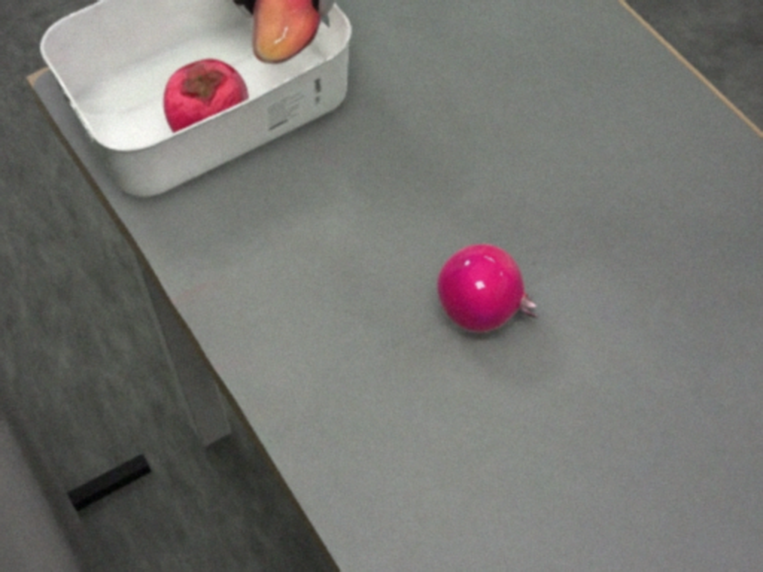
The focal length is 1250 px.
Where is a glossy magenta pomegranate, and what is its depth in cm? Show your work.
Position in the image: (474, 298)
Edge pixels: (439, 299), (522, 276)
Apparent size = sqrt((522 - 439)**2 + (299 - 276)**2) = 86 px
Physical size ~ 7.7 cm
Depth = focal length * physical size / apparent size = 1250 * 7.7 / 86 = 111.9 cm
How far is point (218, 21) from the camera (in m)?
1.382
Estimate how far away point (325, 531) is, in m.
1.048
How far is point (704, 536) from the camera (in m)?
1.029
